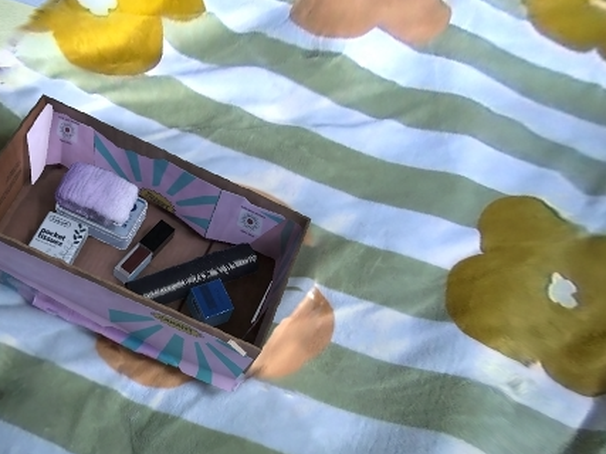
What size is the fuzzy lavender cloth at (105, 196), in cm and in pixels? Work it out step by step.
Actual size ≈ 8.2 cm
Opposite edges: (61, 179), (133, 208)
Apparent size = √((133 - 61)² + (208 - 179)²) = 78 px
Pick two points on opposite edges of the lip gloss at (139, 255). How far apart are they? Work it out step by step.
Actual size ≈ 8.6 cm
Opposite edges: (117, 278), (170, 225)
Apparent size = √((170 - 117)² + (278 - 225)²) = 75 px
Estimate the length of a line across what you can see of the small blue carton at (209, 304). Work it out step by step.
Actual size ≈ 4.6 cm
Opposite edges: (191, 313), (228, 296)
Apparent size = √((228 - 191)² + (313 - 296)²) = 41 px
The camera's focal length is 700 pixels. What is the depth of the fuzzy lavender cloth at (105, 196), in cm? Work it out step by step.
Depth = focal length × actual size / apparent size = 700 × 8.2 / 78 = 73.6 cm
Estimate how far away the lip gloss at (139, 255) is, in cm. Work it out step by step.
Depth = focal length × actual size / apparent size = 700 × 8.6 / 75 = 80.3 cm
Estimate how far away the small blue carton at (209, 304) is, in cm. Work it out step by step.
Depth = focal length × actual size / apparent size = 700 × 4.6 / 41 = 78.5 cm
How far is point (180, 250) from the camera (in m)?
0.805
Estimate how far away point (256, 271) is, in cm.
80.2
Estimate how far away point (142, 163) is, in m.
0.786
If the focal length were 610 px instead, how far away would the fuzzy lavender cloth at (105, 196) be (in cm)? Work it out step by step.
Depth = focal length × actual size / apparent size = 610 × 8.2 / 78 = 64.1 cm
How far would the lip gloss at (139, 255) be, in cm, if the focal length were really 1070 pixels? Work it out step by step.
Depth = focal length × actual size / apparent size = 1070 × 8.6 / 75 = 122.7 cm
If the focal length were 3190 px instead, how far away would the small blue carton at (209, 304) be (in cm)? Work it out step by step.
Depth = focal length × actual size / apparent size = 3190 × 4.6 / 41 = 357.9 cm
